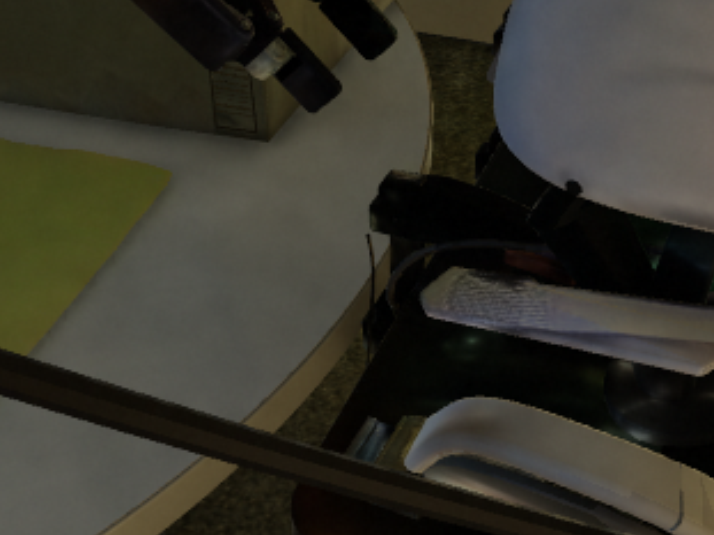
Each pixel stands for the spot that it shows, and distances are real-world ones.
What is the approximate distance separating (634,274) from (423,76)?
503 millimetres

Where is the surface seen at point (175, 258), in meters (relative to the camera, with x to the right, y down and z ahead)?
(-0.125, -0.006, 0.739)

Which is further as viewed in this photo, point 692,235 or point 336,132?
point 336,132

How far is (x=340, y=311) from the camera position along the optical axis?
0.691 metres

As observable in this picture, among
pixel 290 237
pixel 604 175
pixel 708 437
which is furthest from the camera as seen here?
pixel 290 237

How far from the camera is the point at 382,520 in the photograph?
0.457 meters

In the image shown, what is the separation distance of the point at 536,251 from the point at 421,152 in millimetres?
311

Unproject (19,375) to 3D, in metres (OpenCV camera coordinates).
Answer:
(-0.035, 0.011, 0.111)

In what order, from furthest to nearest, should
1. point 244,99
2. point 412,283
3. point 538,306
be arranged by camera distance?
point 244,99
point 412,283
point 538,306

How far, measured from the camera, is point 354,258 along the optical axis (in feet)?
2.411

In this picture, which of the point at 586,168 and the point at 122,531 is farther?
the point at 122,531

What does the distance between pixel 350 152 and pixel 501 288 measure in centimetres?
43.0

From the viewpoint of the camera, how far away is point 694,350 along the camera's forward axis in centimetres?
39.1

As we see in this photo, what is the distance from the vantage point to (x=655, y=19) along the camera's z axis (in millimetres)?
323

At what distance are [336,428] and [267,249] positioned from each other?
26.6 centimetres

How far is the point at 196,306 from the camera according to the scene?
0.697m

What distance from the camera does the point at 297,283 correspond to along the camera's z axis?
2.343 feet

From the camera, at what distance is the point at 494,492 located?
0.354 m

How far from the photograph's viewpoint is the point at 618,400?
19.35 inches

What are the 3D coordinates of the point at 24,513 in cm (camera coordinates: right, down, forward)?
(-17.7, 13.1, 56.2)

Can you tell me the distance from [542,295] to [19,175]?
527mm

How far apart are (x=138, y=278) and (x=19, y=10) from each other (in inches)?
11.37

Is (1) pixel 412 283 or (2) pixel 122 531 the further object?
(1) pixel 412 283
